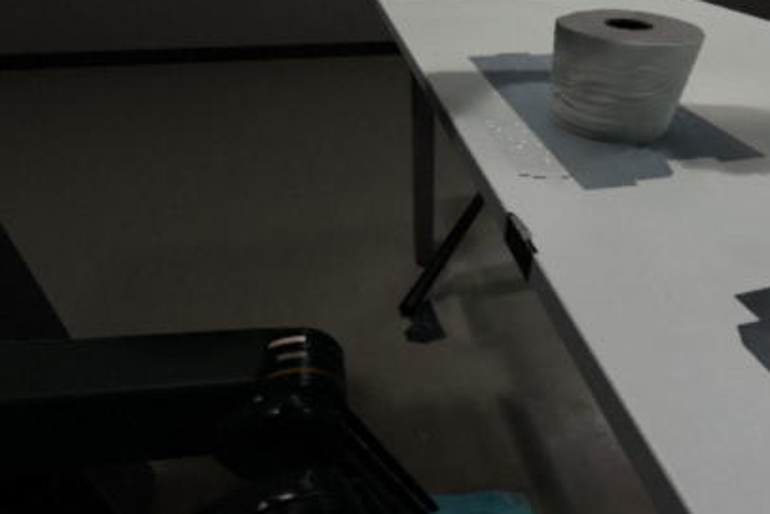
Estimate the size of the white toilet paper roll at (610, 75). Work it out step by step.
Real size ≈ 12.5 cm
Endpoints: (552, 69), (686, 84)
Size in pixels = √((686 - 552)² + (84 - 69)²) = 135 px
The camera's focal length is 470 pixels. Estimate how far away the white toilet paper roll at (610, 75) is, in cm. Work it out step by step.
Depth = focal length × real size / size in pixels = 470 × 12.5 / 135 = 43.5 cm
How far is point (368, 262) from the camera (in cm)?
139.5
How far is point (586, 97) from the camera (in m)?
0.440
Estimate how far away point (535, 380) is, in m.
1.077
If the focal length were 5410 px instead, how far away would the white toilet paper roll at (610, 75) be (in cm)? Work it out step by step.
Depth = focal length × real size / size in pixels = 5410 × 12.5 / 135 = 500.9 cm
